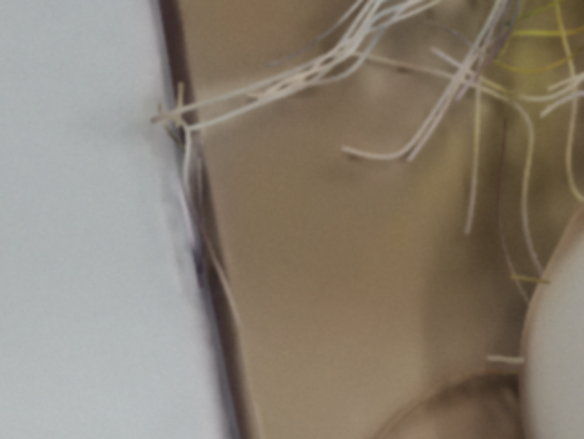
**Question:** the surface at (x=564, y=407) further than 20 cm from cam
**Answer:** Yes.

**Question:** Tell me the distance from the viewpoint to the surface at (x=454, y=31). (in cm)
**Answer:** 43.6 cm.

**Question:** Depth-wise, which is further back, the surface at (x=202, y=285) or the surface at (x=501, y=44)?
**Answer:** The surface at (x=501, y=44).

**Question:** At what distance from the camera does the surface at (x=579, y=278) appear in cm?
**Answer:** 38.4 cm.

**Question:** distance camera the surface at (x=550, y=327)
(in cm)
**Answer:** 38.7 cm.

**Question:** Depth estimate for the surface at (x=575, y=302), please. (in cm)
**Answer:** 38.2 cm.

